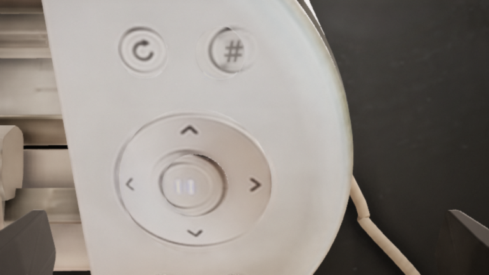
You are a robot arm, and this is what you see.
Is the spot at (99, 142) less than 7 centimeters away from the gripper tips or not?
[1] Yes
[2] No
1
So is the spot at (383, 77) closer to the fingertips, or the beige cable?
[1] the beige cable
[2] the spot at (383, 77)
1
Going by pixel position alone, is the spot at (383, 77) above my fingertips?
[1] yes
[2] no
1
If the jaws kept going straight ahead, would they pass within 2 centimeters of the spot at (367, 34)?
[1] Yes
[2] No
2
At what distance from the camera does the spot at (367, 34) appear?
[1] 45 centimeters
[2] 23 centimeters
2
